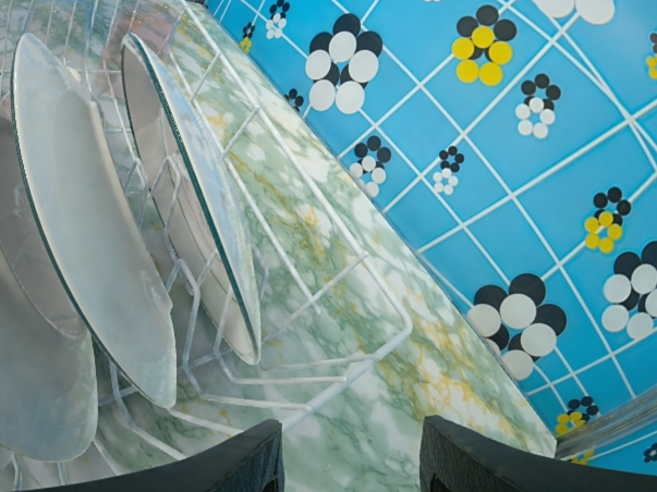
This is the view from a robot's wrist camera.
tip-to-white plate located at [67, 196] offset: left by 8.0 centimetres, then up by 5.6 centimetres, then forward by 1.5 centimetres
wrist cam up-down from the gripper's centerline to the surface at [268, 253]: up by 0.9 centimetres
tool-frame up/down offset to the surface at [46, 299]: up by 1.6 centimetres
end effector to the white wire dish rack located at [313, 405] axial: 7.0 centimetres
